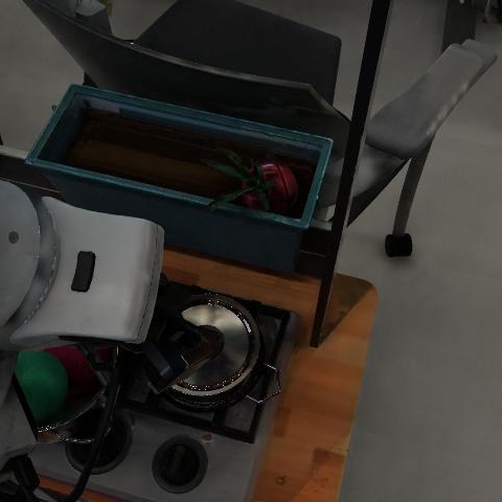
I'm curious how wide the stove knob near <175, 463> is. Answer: Approximately 1.4 inches.
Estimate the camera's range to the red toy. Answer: Around 21.0 inches.
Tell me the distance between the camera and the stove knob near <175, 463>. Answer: Estimated at 20.9 inches.
